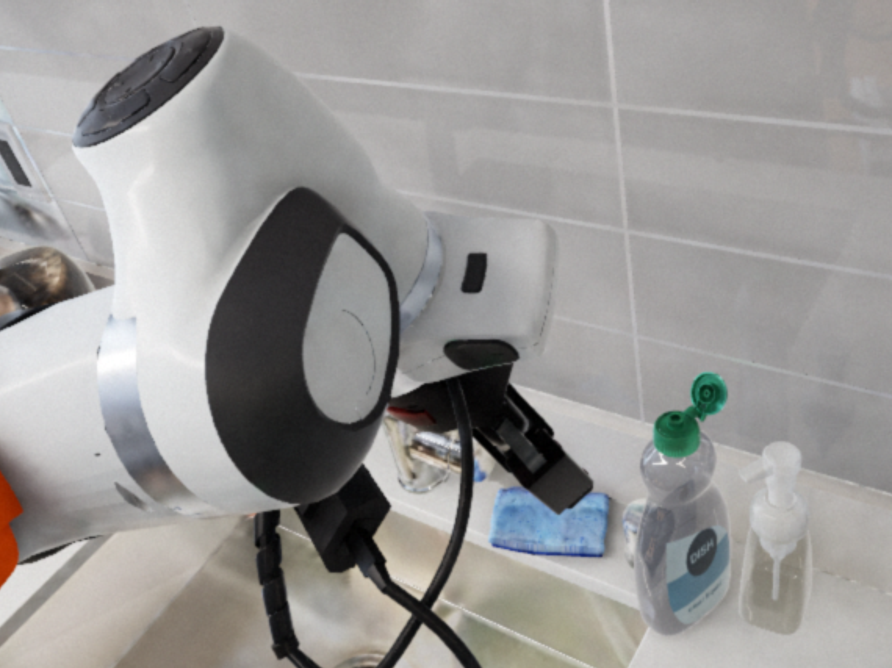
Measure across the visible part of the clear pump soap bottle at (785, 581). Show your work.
True size ≈ 5.8 cm
Edge pixels: (742, 577), (811, 584)
Size in the image = √((811 - 742)² + (584 - 577)²) = 69 px
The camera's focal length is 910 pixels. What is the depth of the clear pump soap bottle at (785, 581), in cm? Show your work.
Distance from the camera = focal length · true size / size in the image = 910 · 5.8 / 69 = 76.5 cm
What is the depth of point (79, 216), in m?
1.160
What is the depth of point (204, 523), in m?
1.120
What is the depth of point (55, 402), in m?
0.317
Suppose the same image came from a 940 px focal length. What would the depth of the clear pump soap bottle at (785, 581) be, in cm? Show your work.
Distance from the camera = focal length · true size / size in the image = 940 · 5.8 / 69 = 79.0 cm
